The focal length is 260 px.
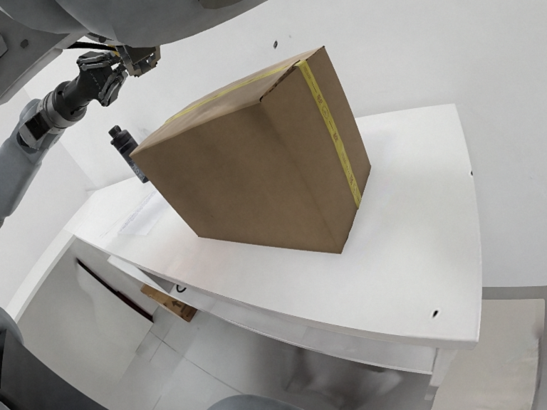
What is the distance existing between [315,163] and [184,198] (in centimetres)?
20.3

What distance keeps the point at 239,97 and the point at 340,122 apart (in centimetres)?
12.2

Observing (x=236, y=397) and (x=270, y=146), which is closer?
(x=270, y=146)

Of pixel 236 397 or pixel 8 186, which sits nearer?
pixel 8 186

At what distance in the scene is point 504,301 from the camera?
593mm

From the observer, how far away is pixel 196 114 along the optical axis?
0.26 m

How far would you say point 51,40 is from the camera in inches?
2.38

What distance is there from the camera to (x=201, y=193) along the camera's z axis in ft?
1.02

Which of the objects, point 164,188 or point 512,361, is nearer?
point 164,188

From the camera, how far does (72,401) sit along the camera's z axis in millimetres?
199

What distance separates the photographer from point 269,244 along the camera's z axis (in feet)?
1.07

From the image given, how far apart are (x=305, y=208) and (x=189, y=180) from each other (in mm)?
149

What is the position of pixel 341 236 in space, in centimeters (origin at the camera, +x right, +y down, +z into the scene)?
(7.2, 3.4, 26.9)

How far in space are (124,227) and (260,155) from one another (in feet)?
2.11

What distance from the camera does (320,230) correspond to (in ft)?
0.83

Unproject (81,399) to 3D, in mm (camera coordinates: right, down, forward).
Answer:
(-274, 278, 226)

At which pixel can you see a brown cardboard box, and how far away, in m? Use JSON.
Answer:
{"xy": [236, 184], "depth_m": 0.263}

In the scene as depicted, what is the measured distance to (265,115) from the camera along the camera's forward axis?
0.18 metres
